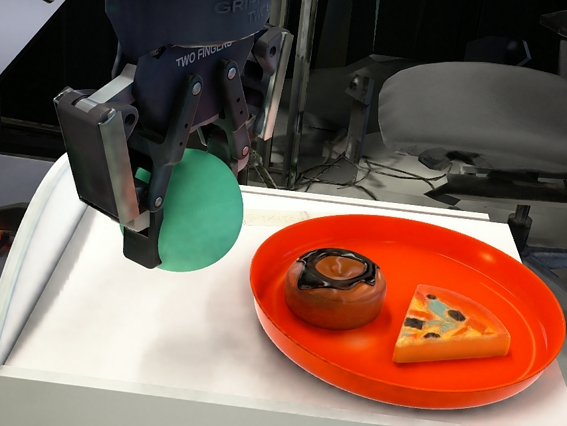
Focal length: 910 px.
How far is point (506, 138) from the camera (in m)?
1.777
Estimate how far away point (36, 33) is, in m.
1.354
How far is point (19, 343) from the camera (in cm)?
49.0
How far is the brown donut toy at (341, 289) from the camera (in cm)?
52.6
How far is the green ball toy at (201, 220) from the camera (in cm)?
46.3
